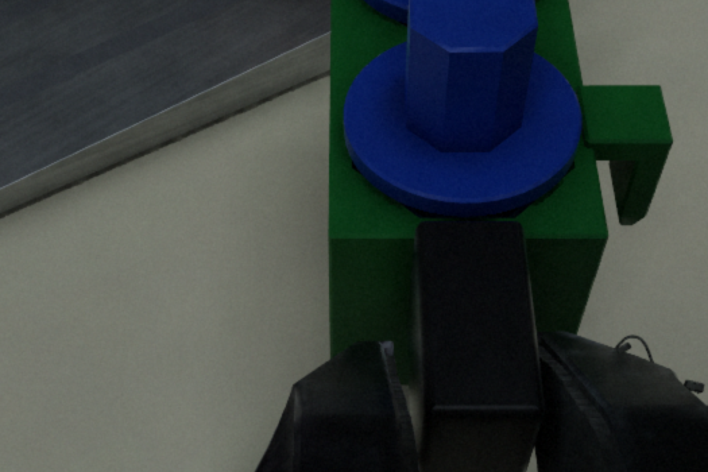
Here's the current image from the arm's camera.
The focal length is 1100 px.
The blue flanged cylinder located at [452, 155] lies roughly 20mm from the fingertips.
